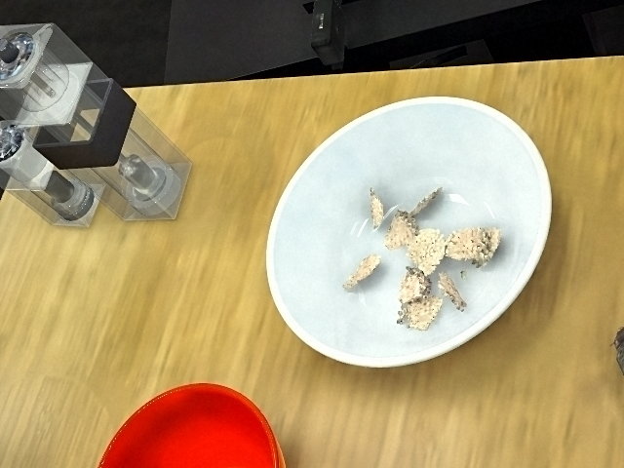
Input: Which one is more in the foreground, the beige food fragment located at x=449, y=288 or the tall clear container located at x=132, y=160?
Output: beige food fragment
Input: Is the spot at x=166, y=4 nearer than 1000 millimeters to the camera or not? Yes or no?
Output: no
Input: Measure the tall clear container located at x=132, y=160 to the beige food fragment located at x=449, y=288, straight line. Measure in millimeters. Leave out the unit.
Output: 217
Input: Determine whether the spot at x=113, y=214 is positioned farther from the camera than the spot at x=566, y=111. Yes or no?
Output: yes
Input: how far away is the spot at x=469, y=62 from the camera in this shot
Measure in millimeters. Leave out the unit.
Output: 1692
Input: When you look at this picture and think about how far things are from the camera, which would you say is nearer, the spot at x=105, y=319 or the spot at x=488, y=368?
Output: spot at x=488, y=368
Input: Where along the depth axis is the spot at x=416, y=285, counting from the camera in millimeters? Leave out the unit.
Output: 578
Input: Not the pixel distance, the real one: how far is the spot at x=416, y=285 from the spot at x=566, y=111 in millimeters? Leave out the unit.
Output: 132
